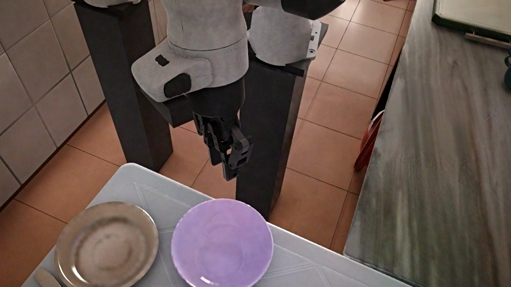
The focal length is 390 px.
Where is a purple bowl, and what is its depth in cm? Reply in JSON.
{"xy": [243, 250], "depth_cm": 63.7}
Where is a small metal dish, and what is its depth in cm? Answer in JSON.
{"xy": [92, 240], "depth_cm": 63.1}
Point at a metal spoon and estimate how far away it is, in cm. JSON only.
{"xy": [45, 275], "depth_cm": 59.1}
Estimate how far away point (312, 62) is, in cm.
212.8
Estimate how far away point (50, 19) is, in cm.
136.7
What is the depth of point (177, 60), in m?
0.413
